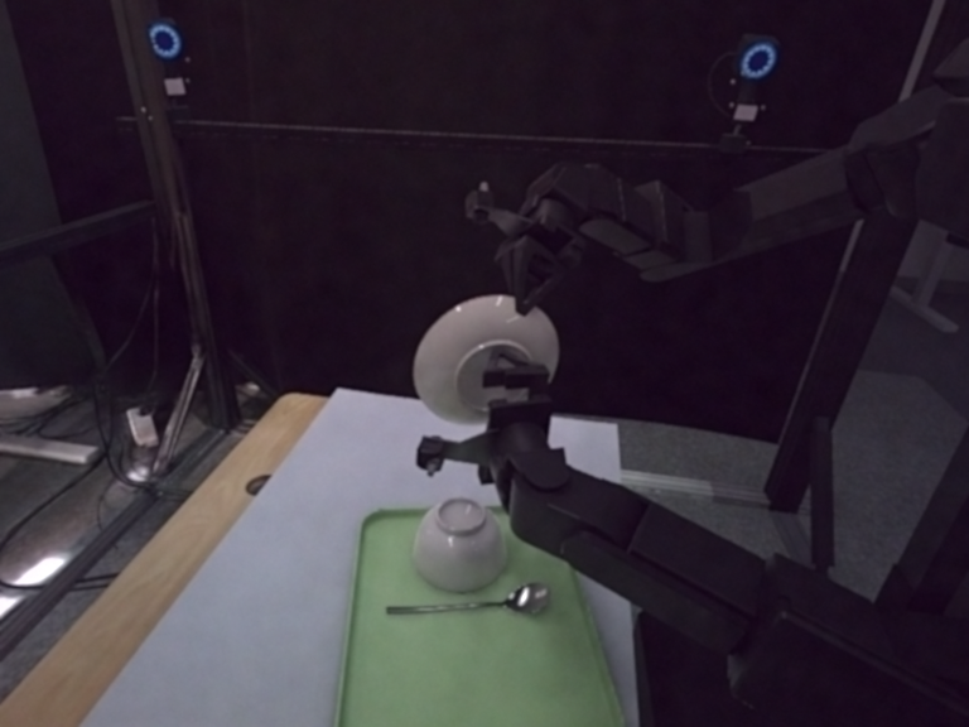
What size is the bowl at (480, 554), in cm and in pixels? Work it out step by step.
Actual size ≈ 10.8 cm
Opposite edges: (450, 498), (465, 591)
Size in pixels = √((465 - 450)² + (591 - 498)²) = 94 px
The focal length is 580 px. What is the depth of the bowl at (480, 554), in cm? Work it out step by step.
Depth = focal length · actual size / size in pixels = 580 · 10.8 / 94 = 66.6 cm
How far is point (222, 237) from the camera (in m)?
2.023
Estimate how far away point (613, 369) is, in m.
2.123
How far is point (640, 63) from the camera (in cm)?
169.3
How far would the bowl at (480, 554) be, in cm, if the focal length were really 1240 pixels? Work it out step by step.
Depth = focal length · actual size / size in pixels = 1240 · 10.8 / 94 = 142.5 cm
